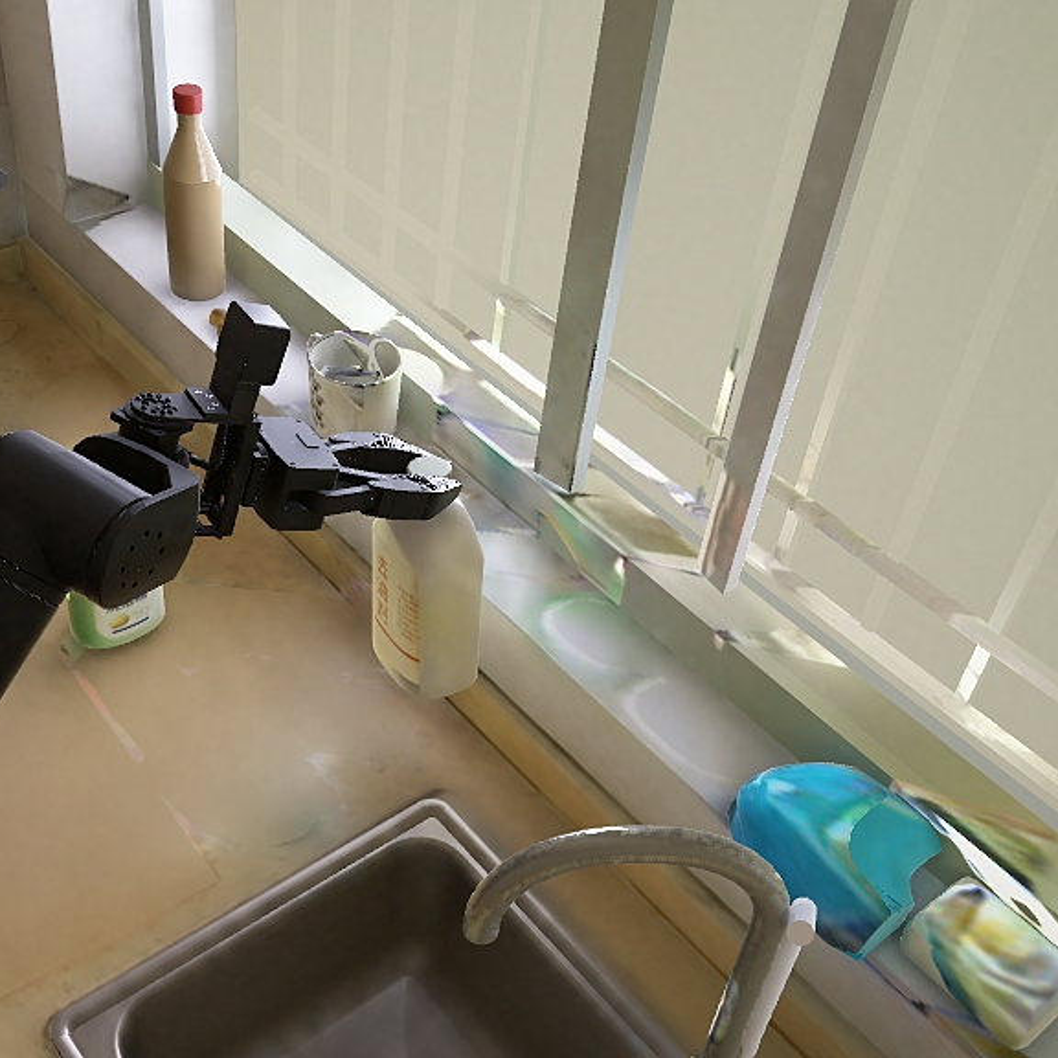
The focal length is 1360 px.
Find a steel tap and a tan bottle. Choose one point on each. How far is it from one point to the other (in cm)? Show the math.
Steel tap: pixel (768, 935), depth ≈ 81.7 cm
Tan bottle: pixel (201, 225), depth ≈ 150.4 cm
Offset across the image ≈ 76.3 cm
Depth offset = 150.4 - 81.7 = 68.7 cm
Distance = √(offset across the image² + depth offset²) = √(76.3² + 68.7²) = 102.7 cm
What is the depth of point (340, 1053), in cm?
122.7
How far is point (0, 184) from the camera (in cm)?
140.6
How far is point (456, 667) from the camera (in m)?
1.164
